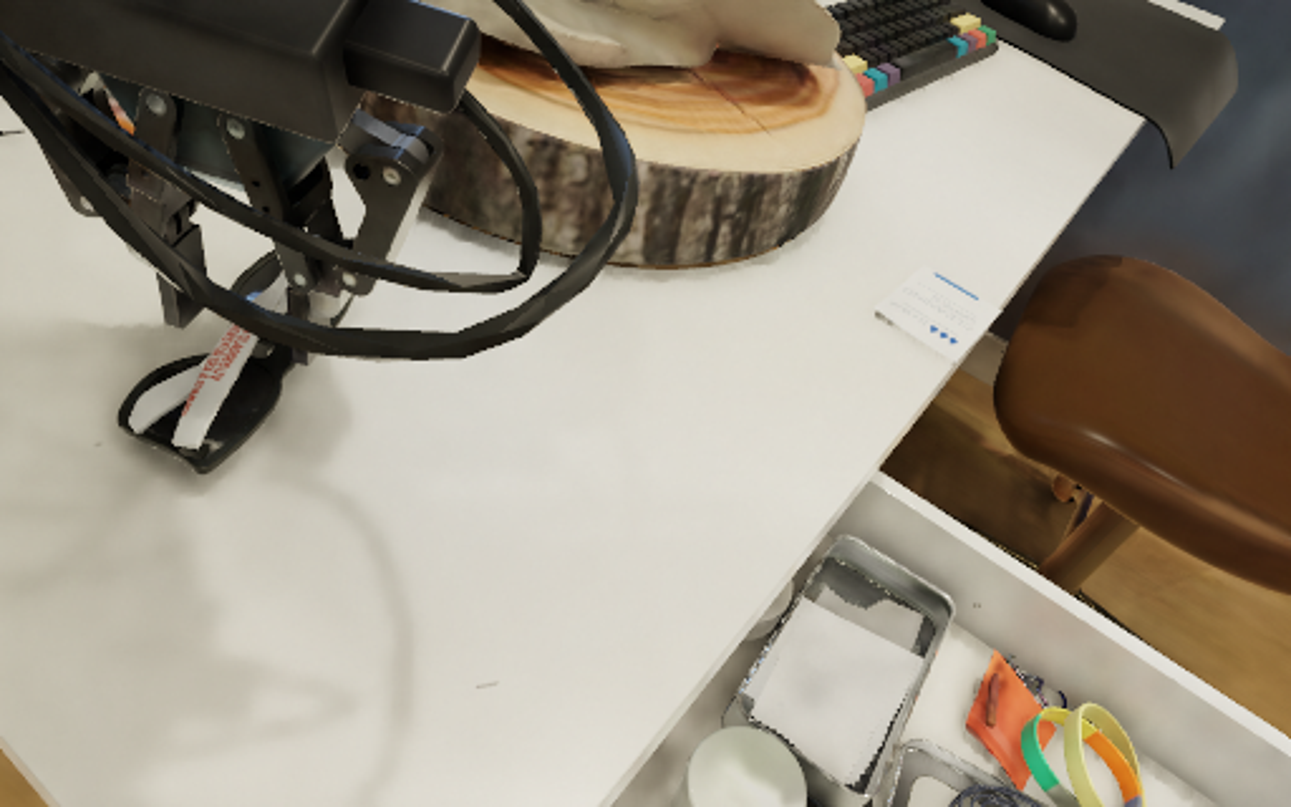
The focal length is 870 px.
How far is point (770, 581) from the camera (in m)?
0.344
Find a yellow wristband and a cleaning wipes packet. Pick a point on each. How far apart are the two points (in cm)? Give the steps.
Yellow wristband: at (1088, 712), depth ≈ 49.0 cm
Cleaning wipes packet: at (951, 324), depth ≈ 50.4 cm
Difference across the image ≈ 23.1 cm
Depth difference = 50.4 - 49.0 = 1.4 cm
Straight-line distance = √(difference across the image² + depth difference²) = √(23.1² + 1.4²) = 23.1 cm
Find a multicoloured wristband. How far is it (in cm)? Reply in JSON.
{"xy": [1035, 762], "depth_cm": 45.9}
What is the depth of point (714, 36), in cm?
48.9
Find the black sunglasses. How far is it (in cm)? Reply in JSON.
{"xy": [165, 407], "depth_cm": 31.6}
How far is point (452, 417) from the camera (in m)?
0.367
